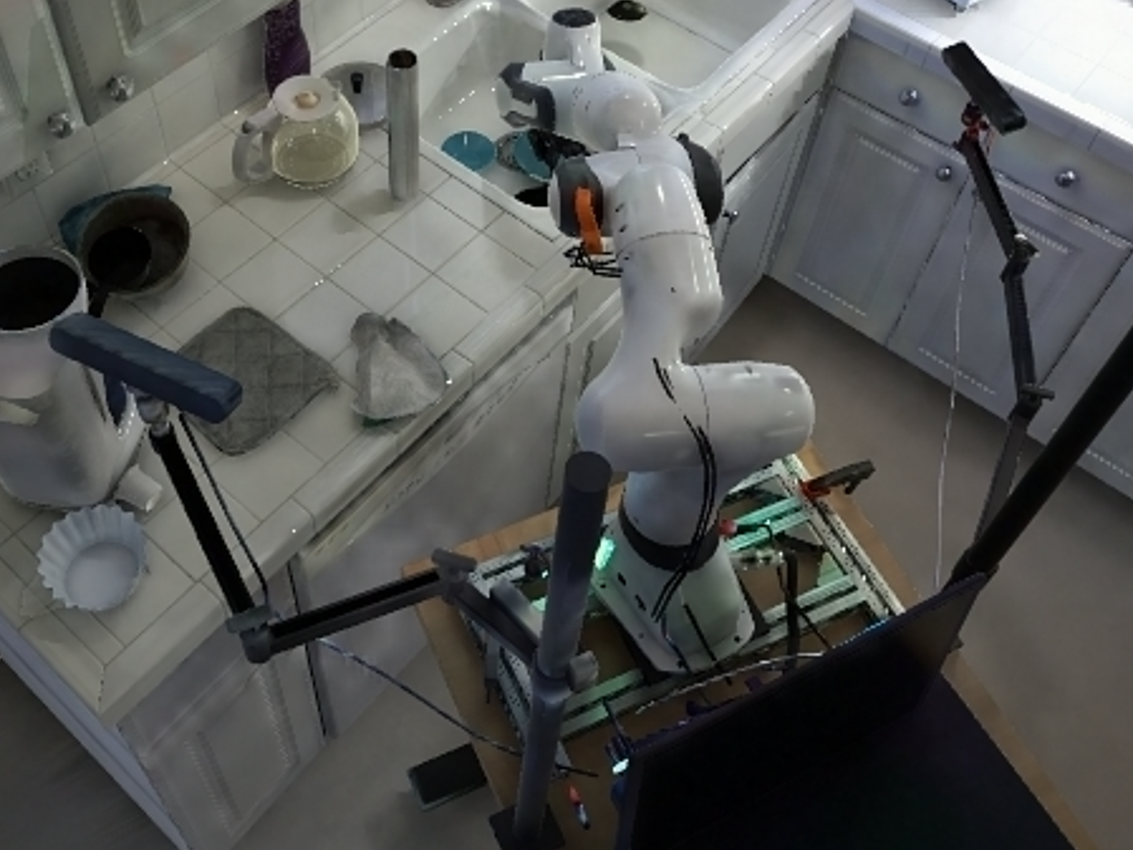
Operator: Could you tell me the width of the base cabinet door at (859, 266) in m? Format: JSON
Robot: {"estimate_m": 0.30}
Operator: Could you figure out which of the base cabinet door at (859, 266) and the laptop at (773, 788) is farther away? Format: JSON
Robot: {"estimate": "base cabinet door"}
